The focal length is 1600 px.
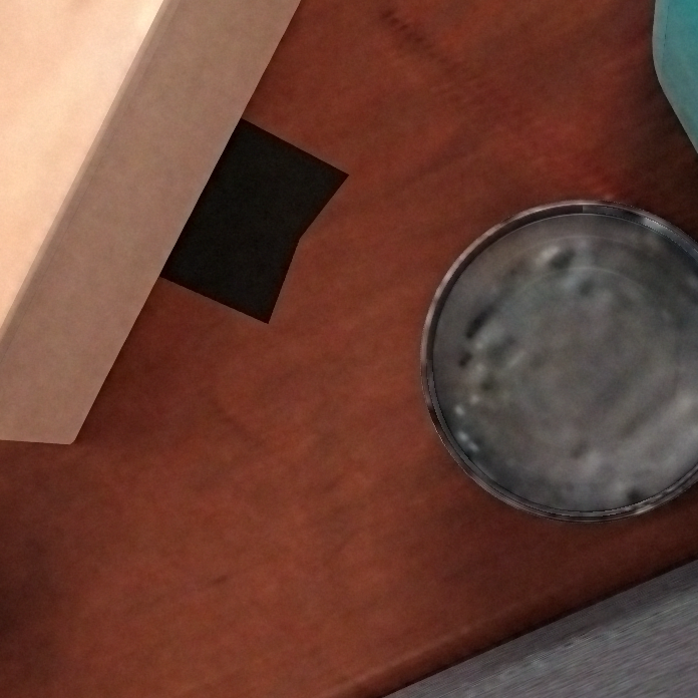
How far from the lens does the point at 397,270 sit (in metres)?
0.399

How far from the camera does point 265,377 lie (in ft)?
1.317

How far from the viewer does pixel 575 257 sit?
0.316 m

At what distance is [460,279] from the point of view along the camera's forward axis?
1.045 feet

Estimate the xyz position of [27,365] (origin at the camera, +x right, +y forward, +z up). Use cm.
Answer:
(-7.0, 34.7, -0.4)

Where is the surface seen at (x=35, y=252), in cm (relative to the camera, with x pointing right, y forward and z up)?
(-6.1, 30.8, 1.9)

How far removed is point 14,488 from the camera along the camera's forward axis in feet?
1.339

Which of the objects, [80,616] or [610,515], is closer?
[610,515]

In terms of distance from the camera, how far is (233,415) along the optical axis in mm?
402

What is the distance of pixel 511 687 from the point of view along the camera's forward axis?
29.5 centimetres

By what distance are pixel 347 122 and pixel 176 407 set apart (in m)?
0.084

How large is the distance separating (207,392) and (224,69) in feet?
0.269

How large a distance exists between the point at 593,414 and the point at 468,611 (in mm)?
94

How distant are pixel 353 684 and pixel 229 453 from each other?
0.211 feet

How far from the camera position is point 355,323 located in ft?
1.311

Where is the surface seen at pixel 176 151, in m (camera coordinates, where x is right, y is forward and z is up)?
(-0.040, 0.371, 0.046)

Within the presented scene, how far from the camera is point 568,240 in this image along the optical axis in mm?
316

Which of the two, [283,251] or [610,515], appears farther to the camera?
[283,251]

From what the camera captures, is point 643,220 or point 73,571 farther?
point 73,571

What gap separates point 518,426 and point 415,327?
87mm

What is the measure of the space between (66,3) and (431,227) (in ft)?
0.400
